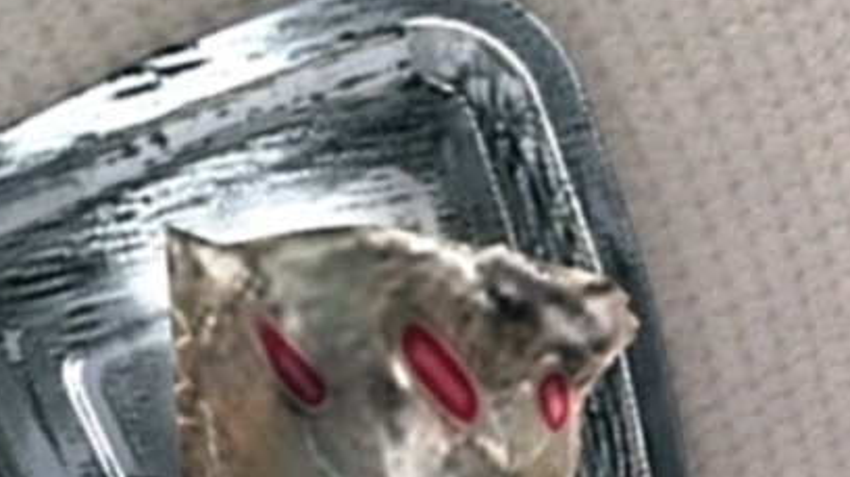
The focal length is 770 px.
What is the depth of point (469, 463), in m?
0.15
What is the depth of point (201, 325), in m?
0.14
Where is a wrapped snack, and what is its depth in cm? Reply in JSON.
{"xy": [376, 438], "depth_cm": 14.2}
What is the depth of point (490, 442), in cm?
14.7
